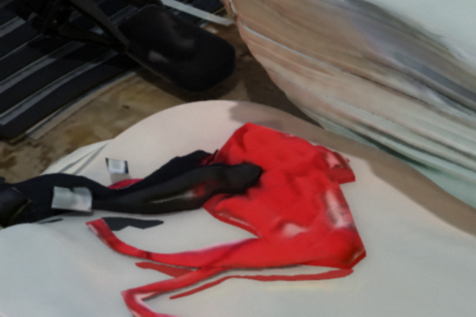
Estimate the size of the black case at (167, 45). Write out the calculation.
Physical size ≈ 11.3 cm
Edges: (120, 21), (228, 77)
Apparent size = √((228 - 120)² + (77 - 21)²) = 122 px
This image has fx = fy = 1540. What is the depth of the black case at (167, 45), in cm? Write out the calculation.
Depth = focal length × physical size / apparent size = 1540 × 11.3 / 122 = 142.6 cm
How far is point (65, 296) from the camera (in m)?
1.021
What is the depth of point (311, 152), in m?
1.153
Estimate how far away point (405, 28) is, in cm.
109.6
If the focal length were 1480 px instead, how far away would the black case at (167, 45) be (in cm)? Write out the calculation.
Depth = focal length × physical size / apparent size = 1480 × 11.3 / 122 = 137.1 cm
